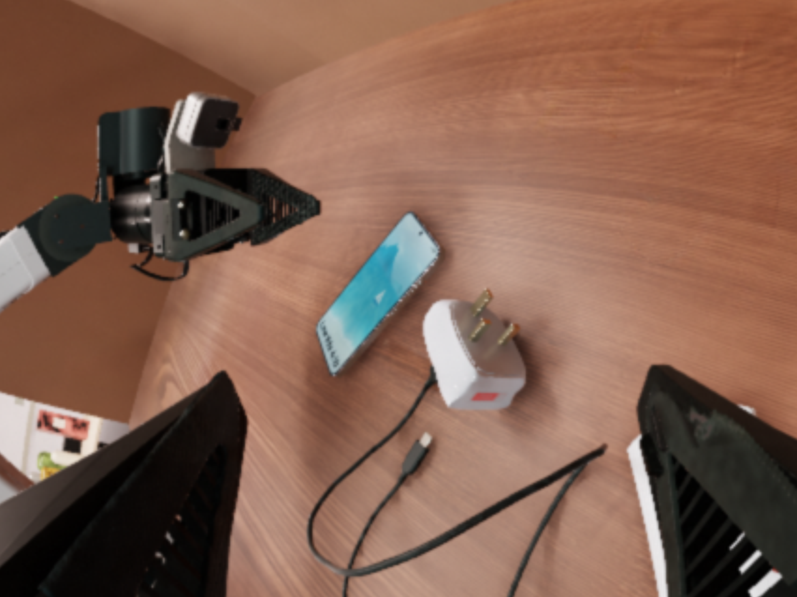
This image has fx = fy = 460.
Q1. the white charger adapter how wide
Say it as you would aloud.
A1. Five centimetres.

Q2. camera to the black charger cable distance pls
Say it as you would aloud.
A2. Sixteen centimetres.

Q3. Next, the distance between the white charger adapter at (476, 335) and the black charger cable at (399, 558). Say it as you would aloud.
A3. Thirteen centimetres.

